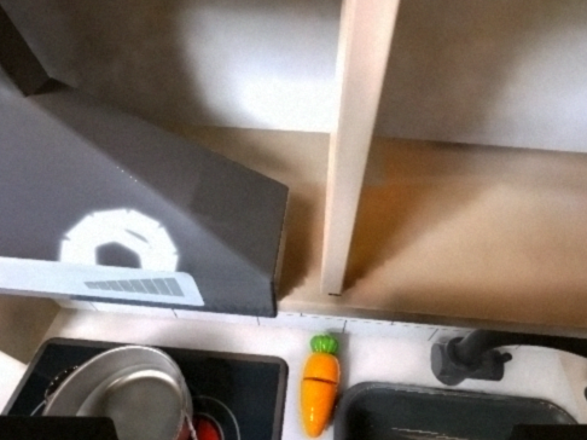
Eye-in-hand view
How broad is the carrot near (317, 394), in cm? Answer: About 2.9 cm.
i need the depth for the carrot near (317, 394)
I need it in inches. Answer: Somewhere near 12.6 in.
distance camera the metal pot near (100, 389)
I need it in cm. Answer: Approximately 34.1 cm.
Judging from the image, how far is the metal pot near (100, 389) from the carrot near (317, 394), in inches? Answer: It comes to 8.6 in.
